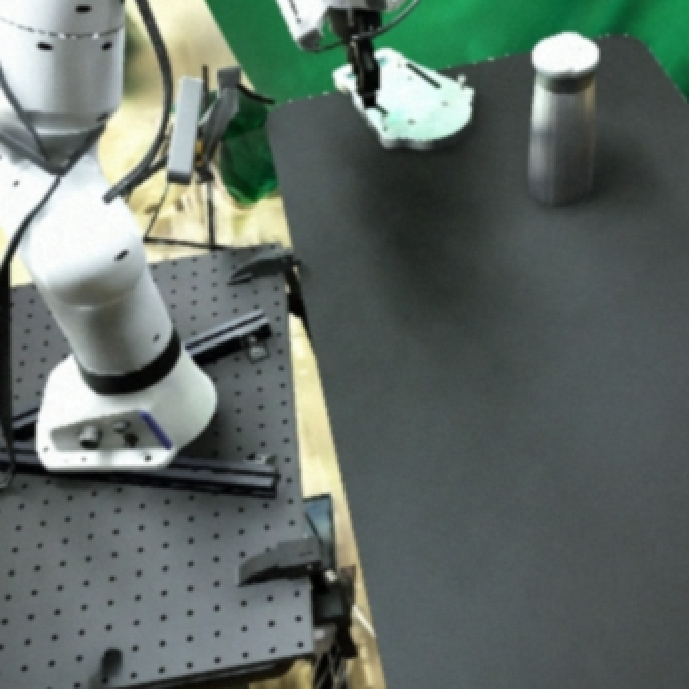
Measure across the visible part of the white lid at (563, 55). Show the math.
Physical size ~ 8.6 cm
Opposite edges: (532, 55), (598, 55)
Size in the image = 598 - 532 = 66 px
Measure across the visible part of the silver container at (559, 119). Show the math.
Physical size ~ 9.0 cm
Opposite edges: (530, 137), (594, 137)
Size in the image = 594 - 530 = 64 px
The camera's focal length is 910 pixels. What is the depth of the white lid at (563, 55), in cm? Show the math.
Depth = focal length * physical size / size in the image = 910 * 8.6 / 66 = 118.6 cm
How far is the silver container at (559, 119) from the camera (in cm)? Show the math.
Depth = focal length * physical size / size in the image = 910 * 9.0 / 64 = 128.0 cm
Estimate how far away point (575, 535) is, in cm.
103.8
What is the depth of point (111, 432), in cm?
108.4
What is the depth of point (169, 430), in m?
1.09
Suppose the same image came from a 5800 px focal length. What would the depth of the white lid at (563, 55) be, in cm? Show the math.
Depth = focal length * physical size / size in the image = 5800 * 8.6 / 66 = 755.8 cm
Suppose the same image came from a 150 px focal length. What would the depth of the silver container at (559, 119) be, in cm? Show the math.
Depth = focal length * physical size / size in the image = 150 * 9.0 / 64 = 21.1 cm
